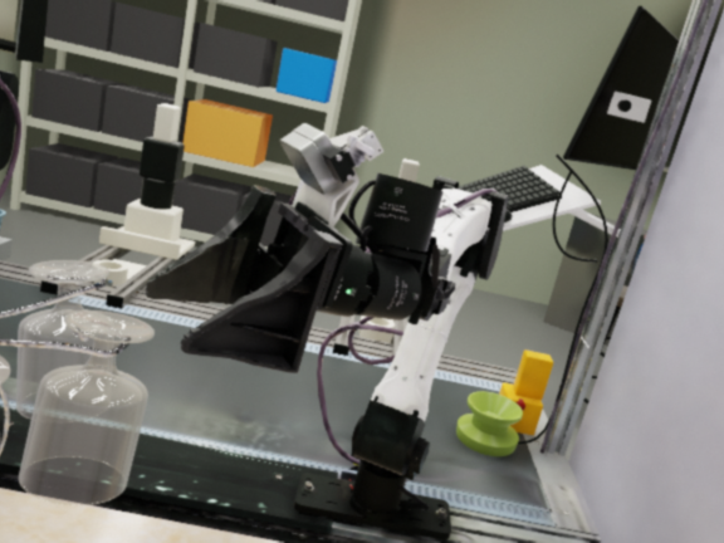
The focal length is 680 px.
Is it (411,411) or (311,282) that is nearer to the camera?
(311,282)

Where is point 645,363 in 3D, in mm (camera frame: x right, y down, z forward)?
(385, 126, 903)

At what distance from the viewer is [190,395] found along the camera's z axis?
107.0 cm

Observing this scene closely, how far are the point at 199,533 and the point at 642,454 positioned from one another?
55.0 cm

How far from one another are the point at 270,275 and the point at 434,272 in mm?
145

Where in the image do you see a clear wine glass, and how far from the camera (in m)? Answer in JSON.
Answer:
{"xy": [91, 426], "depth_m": 0.444}

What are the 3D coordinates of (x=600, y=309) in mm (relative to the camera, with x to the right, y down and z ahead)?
(370, 60, 1039)

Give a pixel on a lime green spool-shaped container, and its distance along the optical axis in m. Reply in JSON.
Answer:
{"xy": [477, 427], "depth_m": 1.090}

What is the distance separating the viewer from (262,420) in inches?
40.96

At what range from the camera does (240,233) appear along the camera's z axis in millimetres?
553

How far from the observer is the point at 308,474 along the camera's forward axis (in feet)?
2.98

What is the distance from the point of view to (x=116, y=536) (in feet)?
2.50

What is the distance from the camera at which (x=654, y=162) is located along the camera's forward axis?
38.58 inches

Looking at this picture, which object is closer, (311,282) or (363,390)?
(311,282)

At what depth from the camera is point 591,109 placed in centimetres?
97.2

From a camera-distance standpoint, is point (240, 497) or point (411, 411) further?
point (240, 497)

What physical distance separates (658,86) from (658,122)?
0.17 meters

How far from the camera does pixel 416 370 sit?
2.695 ft

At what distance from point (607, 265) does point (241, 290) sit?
673 millimetres
